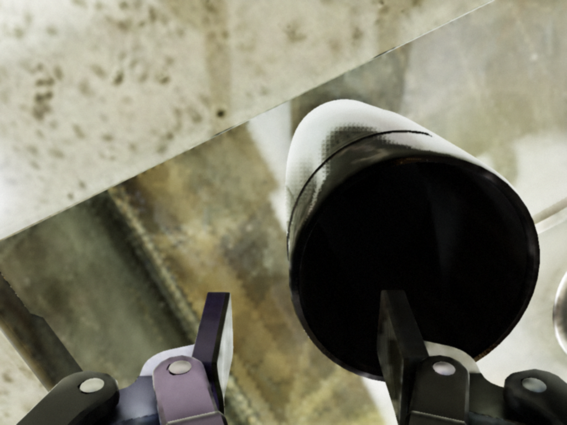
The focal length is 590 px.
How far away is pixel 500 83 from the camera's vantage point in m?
0.347

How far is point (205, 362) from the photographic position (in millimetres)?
143

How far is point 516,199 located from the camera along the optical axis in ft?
0.638

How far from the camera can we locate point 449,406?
0.122m

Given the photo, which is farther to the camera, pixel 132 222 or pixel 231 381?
pixel 231 381

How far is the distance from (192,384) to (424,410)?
1.96 inches

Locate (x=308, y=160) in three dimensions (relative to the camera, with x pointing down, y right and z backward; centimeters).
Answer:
(-2.1, 1.0, -23.7)

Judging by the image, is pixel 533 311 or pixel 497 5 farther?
pixel 533 311

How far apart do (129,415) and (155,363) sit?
0.066 feet

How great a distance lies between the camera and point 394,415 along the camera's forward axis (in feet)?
1.401

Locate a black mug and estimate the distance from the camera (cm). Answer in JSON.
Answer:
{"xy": [442, 247], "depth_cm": 26.9}

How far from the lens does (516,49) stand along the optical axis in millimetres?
341

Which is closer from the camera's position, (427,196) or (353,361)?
(353,361)

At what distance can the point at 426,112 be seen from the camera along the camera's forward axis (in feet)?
1.151

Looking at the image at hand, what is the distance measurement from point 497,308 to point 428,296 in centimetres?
4.0

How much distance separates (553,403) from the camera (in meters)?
0.123

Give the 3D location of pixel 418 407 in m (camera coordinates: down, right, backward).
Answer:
(0.040, 0.028, -0.122)

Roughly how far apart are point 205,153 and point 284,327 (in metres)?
0.130
